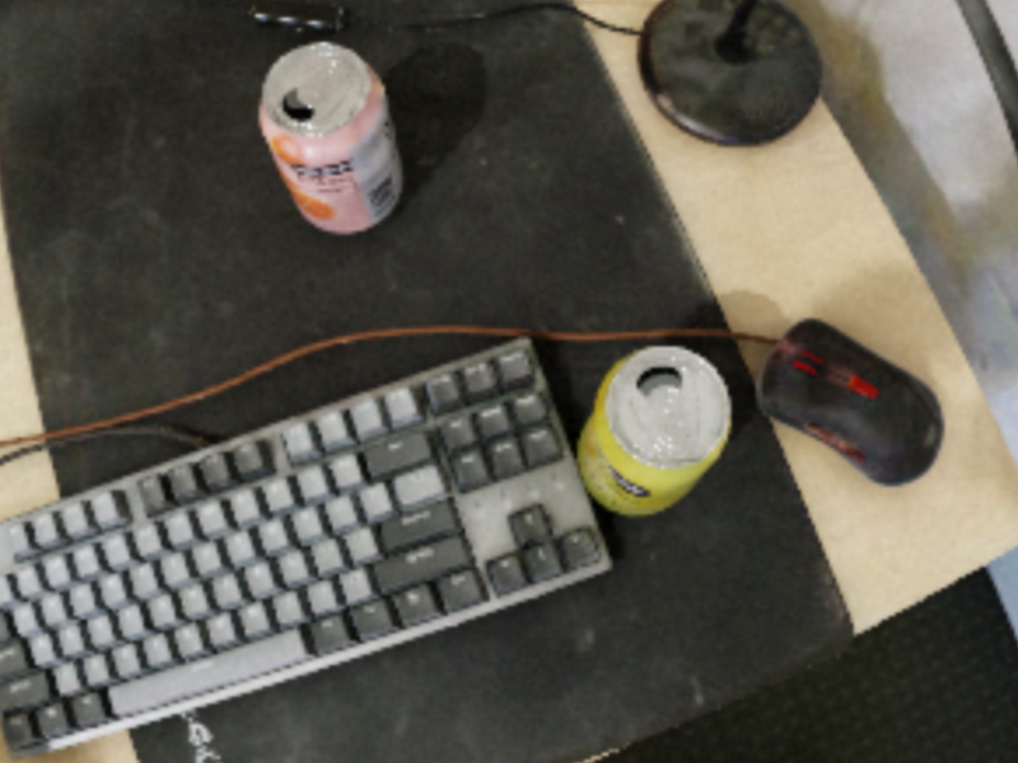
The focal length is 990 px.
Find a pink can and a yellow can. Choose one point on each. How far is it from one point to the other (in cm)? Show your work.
Pink can: at (348, 120), depth ≈ 46.4 cm
Yellow can: at (624, 446), depth ≈ 42.3 cm
Offset in the image plane ≈ 20.1 cm
Depth offset = 46.4 - 42.3 = 4.1 cm
Distance = sqrt(offset in the image plane^2 + depth offset^2) = sqrt(20.1^2 + 4.1^2) = 20.5 cm
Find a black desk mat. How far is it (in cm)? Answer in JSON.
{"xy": [152, 166], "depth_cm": 59.0}
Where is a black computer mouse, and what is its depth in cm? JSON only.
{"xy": [820, 362], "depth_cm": 53.3}
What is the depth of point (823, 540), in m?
0.54
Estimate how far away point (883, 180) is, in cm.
117.8
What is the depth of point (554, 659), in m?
0.52
